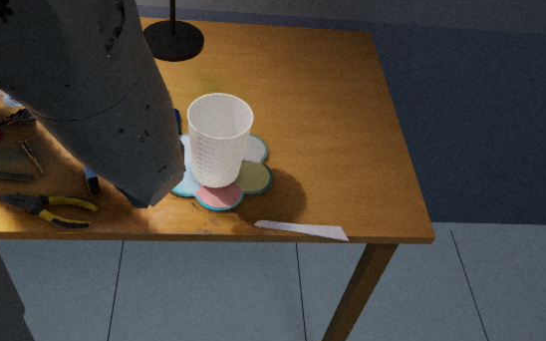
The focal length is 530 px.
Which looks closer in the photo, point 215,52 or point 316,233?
point 316,233

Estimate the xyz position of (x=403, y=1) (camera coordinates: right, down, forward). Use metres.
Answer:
(0.313, -0.408, 1.268)

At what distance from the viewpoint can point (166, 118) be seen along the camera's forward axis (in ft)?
1.636

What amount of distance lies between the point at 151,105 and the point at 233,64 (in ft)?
2.379

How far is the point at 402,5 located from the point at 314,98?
369 millimetres

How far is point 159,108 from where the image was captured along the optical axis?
0.476 meters

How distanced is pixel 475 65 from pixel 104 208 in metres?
1.061

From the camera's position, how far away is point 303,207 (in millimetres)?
924

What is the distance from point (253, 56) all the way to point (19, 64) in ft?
2.891

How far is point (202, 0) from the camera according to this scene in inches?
48.41

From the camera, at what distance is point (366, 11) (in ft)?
4.206

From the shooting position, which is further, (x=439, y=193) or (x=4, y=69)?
(x=439, y=193)

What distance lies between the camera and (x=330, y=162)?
1.004 meters

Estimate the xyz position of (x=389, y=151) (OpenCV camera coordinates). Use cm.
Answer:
(22.8, -3.9, 104.3)

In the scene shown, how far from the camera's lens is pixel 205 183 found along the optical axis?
0.910 meters

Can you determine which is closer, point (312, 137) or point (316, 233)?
point (316, 233)

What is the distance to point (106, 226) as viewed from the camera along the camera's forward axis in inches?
33.35
